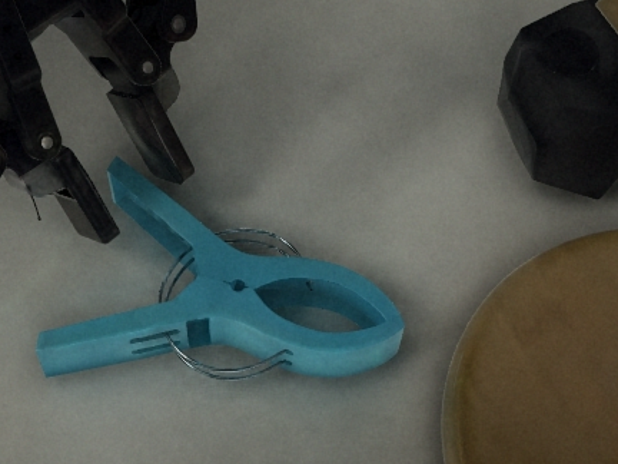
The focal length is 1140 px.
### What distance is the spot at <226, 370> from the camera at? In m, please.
Roughly 0.382 m

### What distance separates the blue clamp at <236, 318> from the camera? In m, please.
Roughly 0.384 m

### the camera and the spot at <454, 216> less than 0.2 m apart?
No

